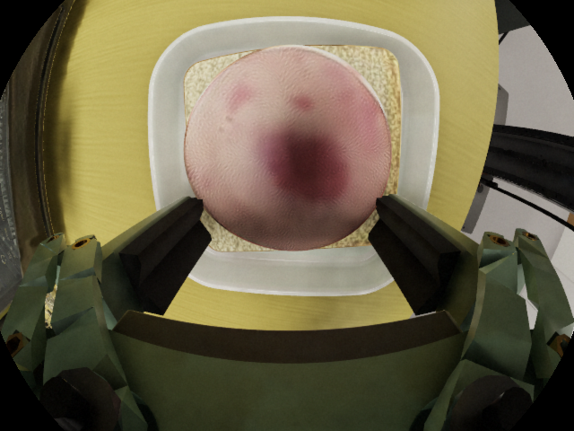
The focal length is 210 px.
Operator: Am I right that pixel column 231, row 204 is closer to the camera than pixel column 330, row 272, or not? Write 1 for yes and 0 for no.
Robot: 1
Operator: Any idea how far the pink ham slice at column 309, row 177 is from pixel column 260, row 342?
Robot: 67 millimetres
Operator: What is the distance between the camera and the pink ham slice at column 309, row 177?
Robot: 81 millimetres
Operator: Which is the more distant of pixel column 213, row 264 and pixel column 260, row 342?
Robot: pixel column 213, row 264
Operator: Compute the depth of pixel column 333, row 59 in camera coordinates.
Robot: 63 millimetres
